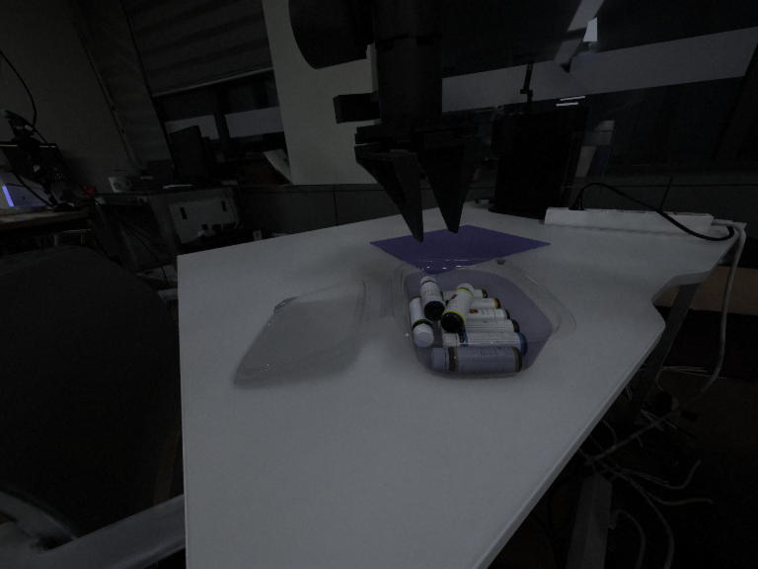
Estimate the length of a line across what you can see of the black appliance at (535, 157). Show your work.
True size ≈ 25.5 cm
Edge pixels: (489, 148), (565, 164)
Size in the image = √((565 - 489)² + (164 - 148)²) = 78 px
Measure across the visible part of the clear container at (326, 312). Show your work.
True size ≈ 32.5 cm
Edge pixels: (263, 324), (572, 315)
Size in the image = √((572 - 263)² + (324 - 315)²) = 309 px
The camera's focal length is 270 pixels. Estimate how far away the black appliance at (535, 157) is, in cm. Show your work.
Depth = focal length × true size / size in the image = 270 × 25.5 / 78 = 88.3 cm
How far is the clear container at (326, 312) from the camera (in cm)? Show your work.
Depth = focal length × true size / size in the image = 270 × 32.5 / 309 = 28.4 cm
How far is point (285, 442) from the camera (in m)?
0.204
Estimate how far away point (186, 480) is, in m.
0.182
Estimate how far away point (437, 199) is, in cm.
28.3
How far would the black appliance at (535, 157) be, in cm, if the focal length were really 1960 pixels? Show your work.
Depth = focal length × true size / size in the image = 1960 × 25.5 / 78 = 640.8 cm
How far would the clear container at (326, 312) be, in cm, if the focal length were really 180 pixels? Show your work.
Depth = focal length × true size / size in the image = 180 × 32.5 / 309 = 18.9 cm
